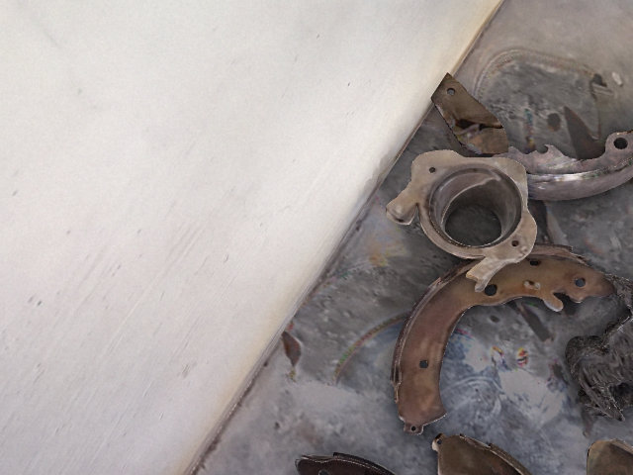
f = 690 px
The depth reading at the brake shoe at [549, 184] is 22.3 inches.
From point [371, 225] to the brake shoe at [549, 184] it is 6.1 inches.
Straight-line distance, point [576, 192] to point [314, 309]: 9.5 inches.
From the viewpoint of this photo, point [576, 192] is 22.8 inches away.
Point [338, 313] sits 23.4 inches from the camera.
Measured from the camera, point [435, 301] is 22.2 inches away.
